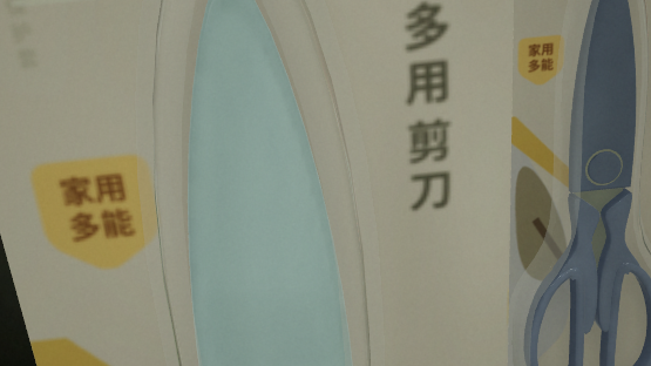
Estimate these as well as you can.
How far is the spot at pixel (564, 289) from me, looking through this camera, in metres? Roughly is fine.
~0.38 m.

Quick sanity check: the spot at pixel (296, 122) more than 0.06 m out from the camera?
Yes.

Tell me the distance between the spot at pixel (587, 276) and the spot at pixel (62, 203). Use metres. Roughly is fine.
~0.30 m.

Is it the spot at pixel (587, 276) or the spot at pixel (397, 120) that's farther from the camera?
The spot at pixel (587, 276).

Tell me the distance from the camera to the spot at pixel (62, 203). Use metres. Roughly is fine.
~0.13 m.

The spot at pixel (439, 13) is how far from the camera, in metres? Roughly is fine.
~0.13 m.

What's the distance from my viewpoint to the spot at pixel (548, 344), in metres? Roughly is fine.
~0.39 m.

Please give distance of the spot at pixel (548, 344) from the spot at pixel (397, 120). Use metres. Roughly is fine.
~0.29 m.

